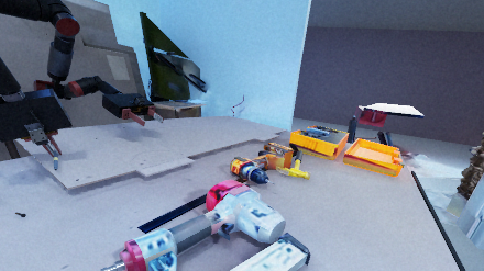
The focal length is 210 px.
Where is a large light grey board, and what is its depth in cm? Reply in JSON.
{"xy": [125, 144], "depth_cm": 78.7}
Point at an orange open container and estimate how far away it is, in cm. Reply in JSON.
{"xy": [360, 154], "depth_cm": 106.5}
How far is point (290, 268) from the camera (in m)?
0.340
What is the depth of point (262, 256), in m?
0.351
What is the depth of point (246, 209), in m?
0.425
